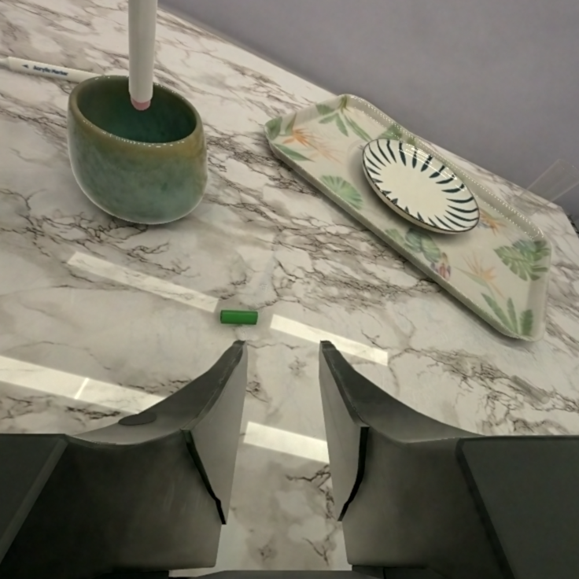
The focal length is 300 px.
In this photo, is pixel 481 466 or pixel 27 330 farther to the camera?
pixel 27 330

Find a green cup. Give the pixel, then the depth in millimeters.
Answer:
(106, 148), 214 millimeters

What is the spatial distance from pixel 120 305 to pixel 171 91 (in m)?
0.19

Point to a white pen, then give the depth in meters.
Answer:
(143, 46), 0.155 meters

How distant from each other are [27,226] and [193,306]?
147 millimetres

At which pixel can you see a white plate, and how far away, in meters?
(412, 186), 0.470 meters

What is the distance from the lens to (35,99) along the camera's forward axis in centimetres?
32.5

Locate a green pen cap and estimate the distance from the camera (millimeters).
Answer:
(230, 319), 251 millimeters

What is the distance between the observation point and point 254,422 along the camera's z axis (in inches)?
8.76

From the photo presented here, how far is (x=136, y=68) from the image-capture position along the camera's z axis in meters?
0.16

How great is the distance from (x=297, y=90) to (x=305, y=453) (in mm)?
580

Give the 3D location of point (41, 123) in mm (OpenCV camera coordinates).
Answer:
(-253, -169, 310)

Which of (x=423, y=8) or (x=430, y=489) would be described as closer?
(x=430, y=489)

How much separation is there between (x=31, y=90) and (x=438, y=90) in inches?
24.74

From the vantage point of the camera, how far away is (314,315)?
0.29 metres

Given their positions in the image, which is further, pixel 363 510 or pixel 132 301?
pixel 132 301

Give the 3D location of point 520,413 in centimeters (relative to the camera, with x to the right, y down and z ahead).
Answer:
(24.2, 13.0, 31.0)

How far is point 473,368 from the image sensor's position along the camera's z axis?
1.058 feet

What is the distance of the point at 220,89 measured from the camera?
0.46 m

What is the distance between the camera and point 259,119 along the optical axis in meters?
0.45

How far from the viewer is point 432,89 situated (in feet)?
1.85
